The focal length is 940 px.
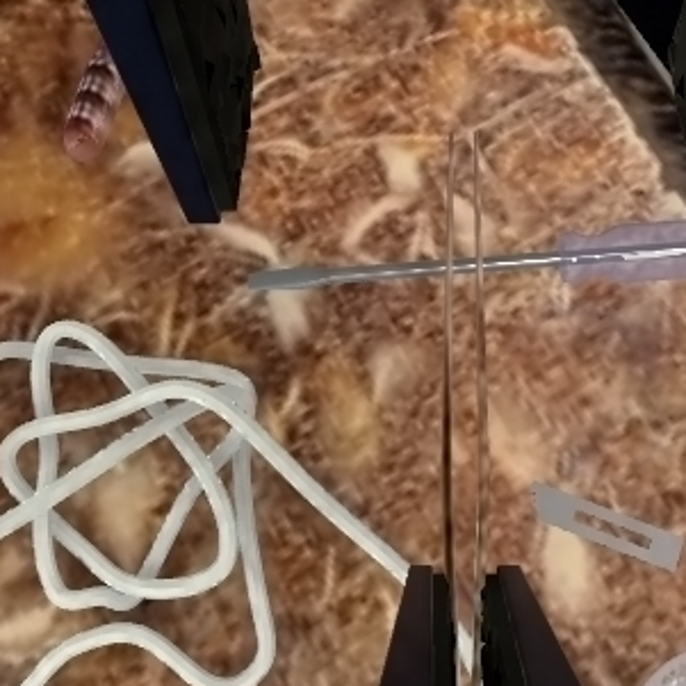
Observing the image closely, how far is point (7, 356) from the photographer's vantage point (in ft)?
0.862

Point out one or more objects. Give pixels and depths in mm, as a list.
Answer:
- white cable (240, 393): 242 mm
- flat grey slotted strip (548, 502): 252 mm

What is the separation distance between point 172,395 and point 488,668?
0.115 m

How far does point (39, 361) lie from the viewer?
253 mm

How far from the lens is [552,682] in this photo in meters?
0.105

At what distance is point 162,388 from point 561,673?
139mm

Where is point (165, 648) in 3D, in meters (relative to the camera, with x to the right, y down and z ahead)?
(-0.043, 0.074, 0.247)

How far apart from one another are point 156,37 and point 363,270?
0.179 meters

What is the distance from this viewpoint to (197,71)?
0.089 m

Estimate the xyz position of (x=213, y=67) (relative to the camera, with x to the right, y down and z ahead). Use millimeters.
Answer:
(-13, -27, 92)

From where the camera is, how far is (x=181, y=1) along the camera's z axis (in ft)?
0.269

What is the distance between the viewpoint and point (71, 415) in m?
0.242

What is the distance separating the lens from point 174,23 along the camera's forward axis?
8.3 cm

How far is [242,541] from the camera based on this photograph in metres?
0.251
